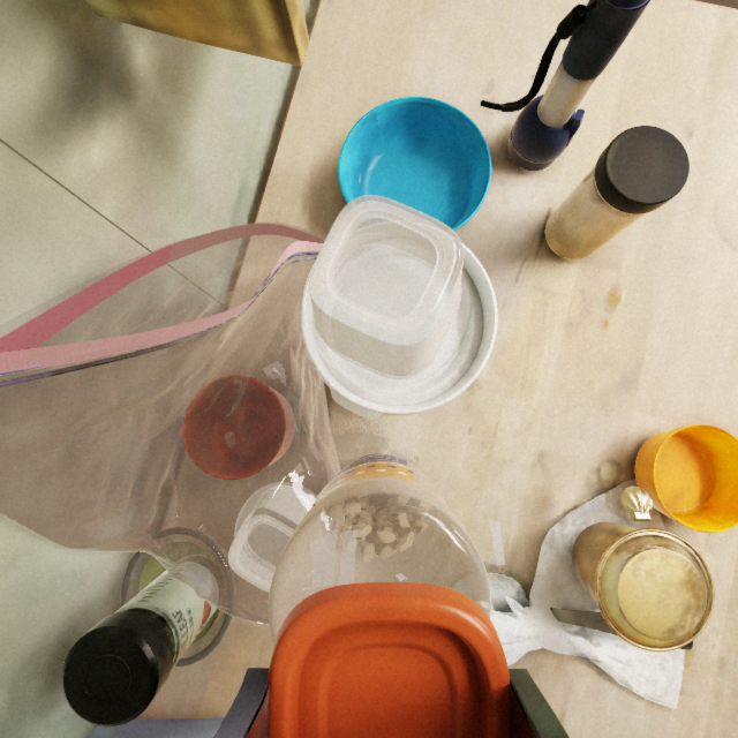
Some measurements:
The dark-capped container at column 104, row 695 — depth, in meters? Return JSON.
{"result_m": 0.224}
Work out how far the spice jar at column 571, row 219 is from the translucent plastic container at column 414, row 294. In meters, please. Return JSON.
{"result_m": 0.229}
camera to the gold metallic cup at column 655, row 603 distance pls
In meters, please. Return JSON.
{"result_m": 0.270}
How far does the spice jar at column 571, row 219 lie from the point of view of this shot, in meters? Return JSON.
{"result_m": 0.320}
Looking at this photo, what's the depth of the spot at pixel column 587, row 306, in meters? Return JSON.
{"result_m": 0.362}
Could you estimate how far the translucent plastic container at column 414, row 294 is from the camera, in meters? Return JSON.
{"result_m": 0.151}
